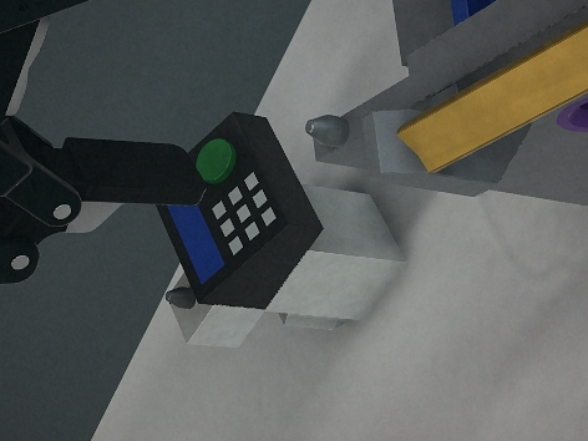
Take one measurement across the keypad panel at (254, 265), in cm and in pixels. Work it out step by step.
Physical span ~ 6.7 cm
Opposite edges: (195, 345), (314, 185)
Span in pixels = sqrt((314 - 195)**2 + (345 - 185)**2) = 199 px
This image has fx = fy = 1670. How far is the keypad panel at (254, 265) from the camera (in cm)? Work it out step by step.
Depth = focal length * physical span / span in pixels = 1670 * 6.7 / 199 = 56.2 cm
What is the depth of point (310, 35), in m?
0.621
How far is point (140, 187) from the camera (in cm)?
45.6
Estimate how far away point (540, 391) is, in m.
0.506
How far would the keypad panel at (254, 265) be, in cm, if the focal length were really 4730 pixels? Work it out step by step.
Depth = focal length * physical span / span in pixels = 4730 * 6.7 / 199 = 159.3 cm
